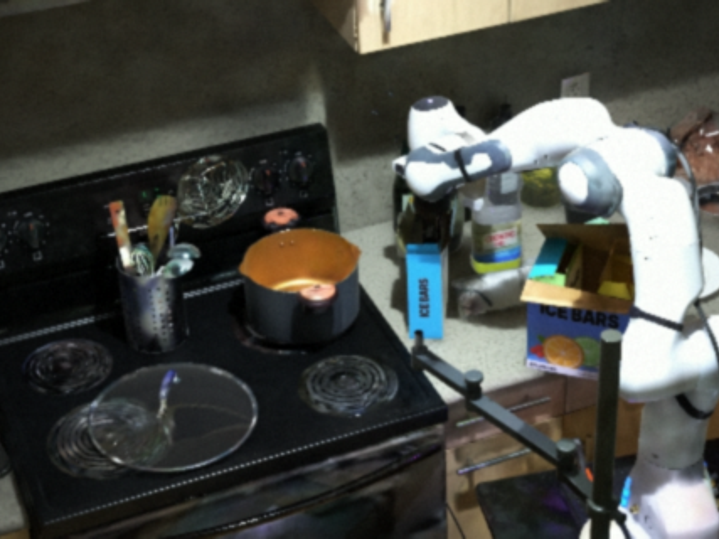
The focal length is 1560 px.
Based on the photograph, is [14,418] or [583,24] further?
[583,24]

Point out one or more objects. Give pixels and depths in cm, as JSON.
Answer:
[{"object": "pot", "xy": [288, 280], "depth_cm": 317.7}, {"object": "glass pan lid", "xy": [184, 437], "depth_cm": 276.0}, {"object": "wooden utensil", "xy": [162, 213], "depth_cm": 297.7}, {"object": "steel bowl", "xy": [714, 196], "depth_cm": 350.9}]

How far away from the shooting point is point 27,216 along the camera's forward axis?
2982 mm

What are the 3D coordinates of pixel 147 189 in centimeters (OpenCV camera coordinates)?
(-41.4, -15.6, 305.2)

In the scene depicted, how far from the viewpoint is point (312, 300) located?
2889 millimetres

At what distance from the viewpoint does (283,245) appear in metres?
3.13

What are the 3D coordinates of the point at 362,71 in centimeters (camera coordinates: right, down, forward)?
(0.7, -41.1, 324.1)

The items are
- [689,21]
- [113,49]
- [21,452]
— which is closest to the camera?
[21,452]

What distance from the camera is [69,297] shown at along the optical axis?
10.208 feet

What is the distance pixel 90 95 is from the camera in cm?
302.9

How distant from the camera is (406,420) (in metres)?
2.83

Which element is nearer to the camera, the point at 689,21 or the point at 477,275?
the point at 477,275

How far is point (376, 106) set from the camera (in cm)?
329.9

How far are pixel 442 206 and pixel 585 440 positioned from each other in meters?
0.61

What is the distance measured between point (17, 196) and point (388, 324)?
2.473 feet

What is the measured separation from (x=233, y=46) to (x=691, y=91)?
1.15 m

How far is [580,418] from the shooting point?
3180 mm

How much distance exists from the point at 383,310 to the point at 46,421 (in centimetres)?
73.0
